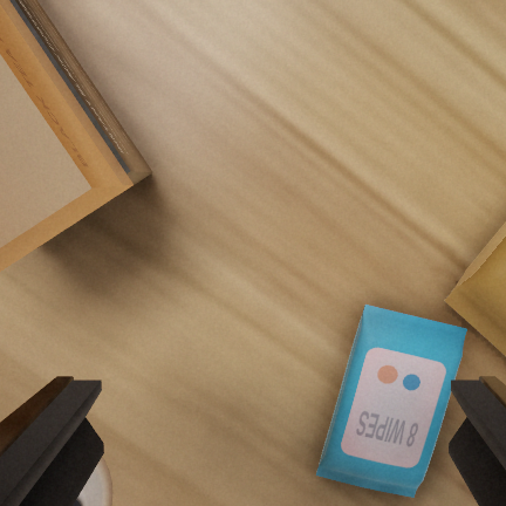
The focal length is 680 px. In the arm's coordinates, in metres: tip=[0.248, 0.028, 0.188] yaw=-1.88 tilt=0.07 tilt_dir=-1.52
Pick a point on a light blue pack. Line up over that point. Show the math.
Light blue pack: at (392, 384)
Spot straight below the gripper: (258, 299)
Gap right in the picture: about 0.066 m
Gap up in the picture: about -0.039 m
Picture right, in the arm's axes = (cos(yaw), sin(yaw)) = (cos(-1.88), sin(-1.88)) = (-0.304, -0.953)
Picture up, in the arm's axes = (-sin(yaw), cos(yaw)) = (0.953, -0.304)
Move = gap right * picture right + gap up * picture up = 0.066 * (-0.304, -0.953) + (-0.039) * (0.953, -0.304) = (-0.057, -0.051) m
Target = tip + move = (0.248, 0.028) + (-0.057, -0.051) = (0.191, -0.023) m
Distance to move = sqrt((-0.057)^2 + (-0.051)^2) = 0.076 m
Lined up to begin with (within 0.02 m)? 0.076 >= 0.02, so no
